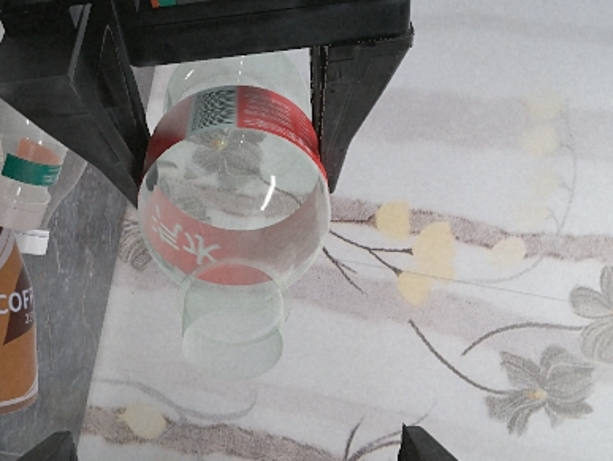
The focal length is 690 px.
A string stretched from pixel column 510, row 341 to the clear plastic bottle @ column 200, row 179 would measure 0.57 m.
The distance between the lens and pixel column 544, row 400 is 0.69 m.
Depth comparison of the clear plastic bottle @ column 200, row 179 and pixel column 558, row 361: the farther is pixel column 558, row 361.
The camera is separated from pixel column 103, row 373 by 0.72 m.
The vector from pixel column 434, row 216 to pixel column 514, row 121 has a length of 0.13 m.
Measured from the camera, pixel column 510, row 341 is 0.70 m away.
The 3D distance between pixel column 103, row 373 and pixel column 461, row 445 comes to 0.38 m.
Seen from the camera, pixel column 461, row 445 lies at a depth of 0.69 m.
